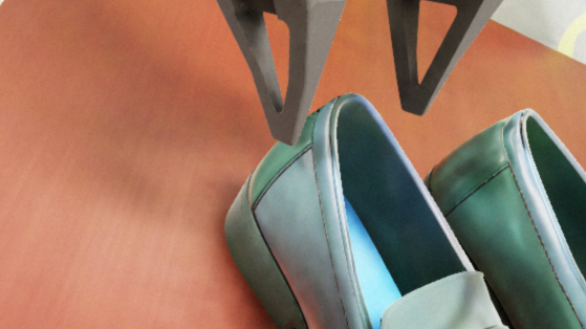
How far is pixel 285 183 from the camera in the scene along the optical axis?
349 mm

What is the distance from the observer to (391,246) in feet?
1.30

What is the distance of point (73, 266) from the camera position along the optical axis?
0.35 meters

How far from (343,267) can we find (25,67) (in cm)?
23.6

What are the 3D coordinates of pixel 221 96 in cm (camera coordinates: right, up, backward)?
(-4.8, 4.6, -48.4)

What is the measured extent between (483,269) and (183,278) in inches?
7.09

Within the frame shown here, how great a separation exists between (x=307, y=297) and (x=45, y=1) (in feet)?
0.90

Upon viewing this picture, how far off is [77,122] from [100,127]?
13 mm

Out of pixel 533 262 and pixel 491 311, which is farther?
pixel 533 262

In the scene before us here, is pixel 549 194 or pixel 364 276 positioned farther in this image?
pixel 549 194

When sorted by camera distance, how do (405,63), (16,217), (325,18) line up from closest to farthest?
(325,18) < (16,217) < (405,63)

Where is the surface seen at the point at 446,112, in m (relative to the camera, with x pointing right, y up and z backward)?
(0.127, 0.043, -0.593)

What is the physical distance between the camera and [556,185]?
45.7 centimetres

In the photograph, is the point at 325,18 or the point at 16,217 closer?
the point at 325,18

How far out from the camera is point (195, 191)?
418 mm

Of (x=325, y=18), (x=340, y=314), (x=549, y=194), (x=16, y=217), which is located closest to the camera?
(x=325, y=18)

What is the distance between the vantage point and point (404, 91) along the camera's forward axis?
0.39 metres

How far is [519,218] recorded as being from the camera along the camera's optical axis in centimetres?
40.3

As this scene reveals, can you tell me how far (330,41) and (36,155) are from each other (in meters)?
0.19

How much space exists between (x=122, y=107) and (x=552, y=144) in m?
0.27

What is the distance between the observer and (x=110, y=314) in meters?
0.34

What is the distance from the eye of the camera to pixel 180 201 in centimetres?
40.7

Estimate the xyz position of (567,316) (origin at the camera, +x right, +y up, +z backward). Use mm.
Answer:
(150, -83, -392)
